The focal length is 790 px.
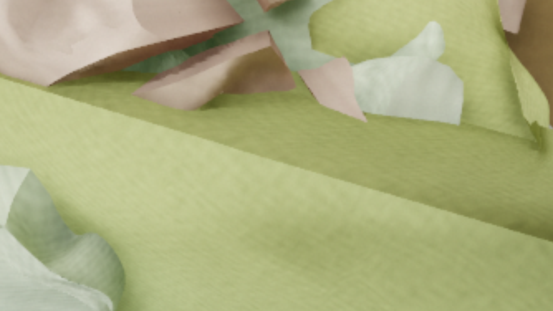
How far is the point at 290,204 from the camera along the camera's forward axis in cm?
16.1

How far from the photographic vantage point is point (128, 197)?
7.33 inches

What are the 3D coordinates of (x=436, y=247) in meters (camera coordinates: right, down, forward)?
(0.030, 0.017, 0.150)

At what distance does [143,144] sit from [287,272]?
0.042 meters

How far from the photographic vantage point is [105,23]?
175 millimetres

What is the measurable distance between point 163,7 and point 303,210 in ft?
0.203

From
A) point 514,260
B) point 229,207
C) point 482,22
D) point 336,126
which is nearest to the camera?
point 514,260

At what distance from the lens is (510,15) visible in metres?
0.245

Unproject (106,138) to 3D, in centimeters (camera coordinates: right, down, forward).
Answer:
(-3.8, -0.4, 17.6)

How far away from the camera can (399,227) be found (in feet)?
0.496

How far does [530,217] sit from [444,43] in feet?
0.292

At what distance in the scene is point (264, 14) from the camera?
0.222m

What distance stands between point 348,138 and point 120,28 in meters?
0.057

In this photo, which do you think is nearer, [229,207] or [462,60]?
[229,207]

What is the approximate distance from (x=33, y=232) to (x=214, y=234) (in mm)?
49

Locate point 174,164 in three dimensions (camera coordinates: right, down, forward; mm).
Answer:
(-22, 2, 171)

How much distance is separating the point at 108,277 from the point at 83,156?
0.116 ft

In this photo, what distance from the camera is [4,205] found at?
0.194 metres

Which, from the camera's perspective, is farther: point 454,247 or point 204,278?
point 204,278

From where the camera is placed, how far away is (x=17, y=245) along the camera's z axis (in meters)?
0.190

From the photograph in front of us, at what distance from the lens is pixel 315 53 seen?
0.739ft

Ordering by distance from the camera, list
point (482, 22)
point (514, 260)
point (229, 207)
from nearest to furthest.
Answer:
point (514, 260), point (229, 207), point (482, 22)

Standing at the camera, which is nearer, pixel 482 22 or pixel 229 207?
pixel 229 207
